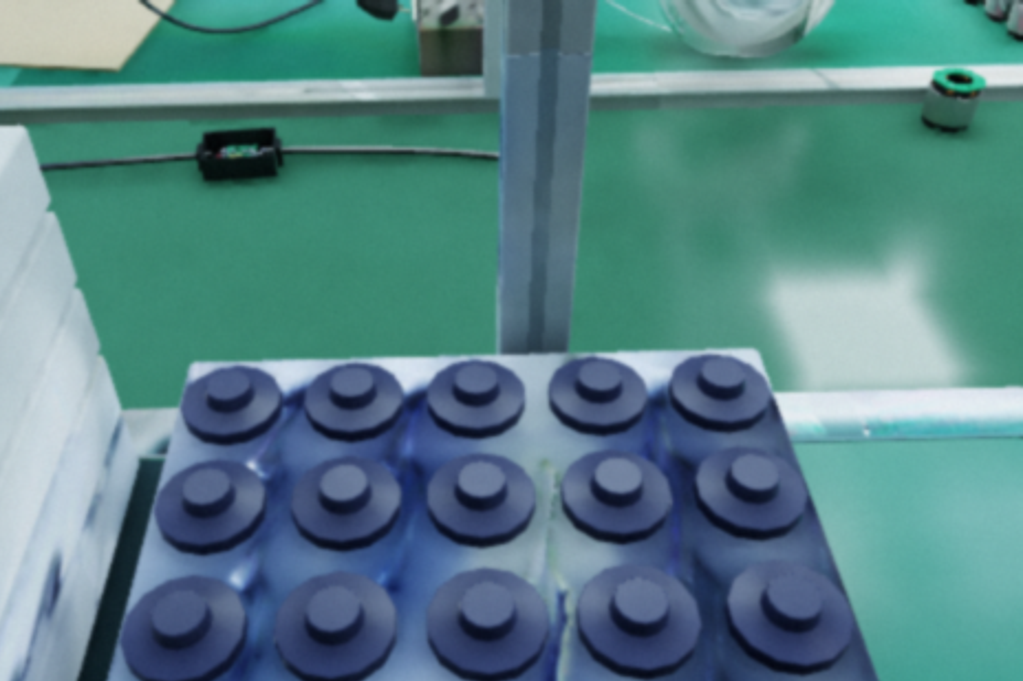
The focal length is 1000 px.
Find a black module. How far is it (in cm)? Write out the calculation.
Pixel: (243, 161)
Endpoints: (196, 157), (281, 151)
Size in the image = √((281 - 196)² + (157 - 151)²) = 85 px
True size ≈ 7.1 cm
Distance = focal length · true size / size in the image = 1000 · 7.1 / 85 = 83.5 cm
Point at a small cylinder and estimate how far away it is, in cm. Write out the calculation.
Pixel: (960, 104)
Endpoints: (941, 131), (962, 68)
Size in the image = √((962 - 941)² + (131 - 68)²) = 66 px
True size ≈ 5.9 cm
Distance = focal length · true size / size in the image = 1000 · 5.9 / 66 = 89.4 cm
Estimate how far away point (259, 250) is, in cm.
77.7
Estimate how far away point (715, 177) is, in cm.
84.6
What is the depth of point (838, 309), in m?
0.714
